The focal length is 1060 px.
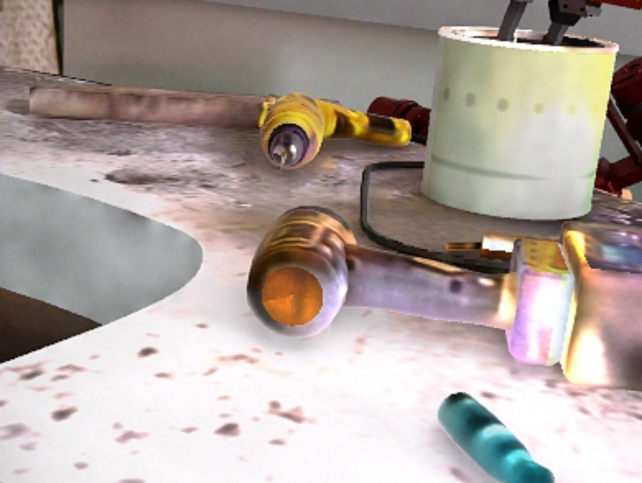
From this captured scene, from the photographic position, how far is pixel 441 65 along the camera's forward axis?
0.977m

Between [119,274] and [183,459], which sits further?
[119,274]

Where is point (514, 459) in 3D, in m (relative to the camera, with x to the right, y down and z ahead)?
(0.085, 0.095, 0.465)

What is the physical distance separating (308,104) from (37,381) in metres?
0.615

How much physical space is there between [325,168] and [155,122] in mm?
272

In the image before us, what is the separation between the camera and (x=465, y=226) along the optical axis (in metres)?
0.918

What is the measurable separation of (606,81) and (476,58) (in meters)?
0.121

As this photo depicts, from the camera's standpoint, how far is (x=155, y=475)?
45.9 cm

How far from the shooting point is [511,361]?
62.5cm

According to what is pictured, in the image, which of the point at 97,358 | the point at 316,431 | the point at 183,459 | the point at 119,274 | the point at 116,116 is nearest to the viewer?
the point at 183,459

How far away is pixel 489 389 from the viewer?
582mm

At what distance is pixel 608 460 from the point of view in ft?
1.681

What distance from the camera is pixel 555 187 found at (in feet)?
3.125

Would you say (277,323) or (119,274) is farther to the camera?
(119,274)

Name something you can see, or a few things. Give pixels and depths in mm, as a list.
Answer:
- yellow drill [287, 144]: 993 mm
- open round container [548, 103]: 927 mm
- teal handled screwdriver [453, 416]: 504 mm
- black power cord [367, 233]: 848 mm

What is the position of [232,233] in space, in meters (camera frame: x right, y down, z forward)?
(-0.070, -0.006, 0.837)

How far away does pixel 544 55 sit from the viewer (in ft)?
3.002
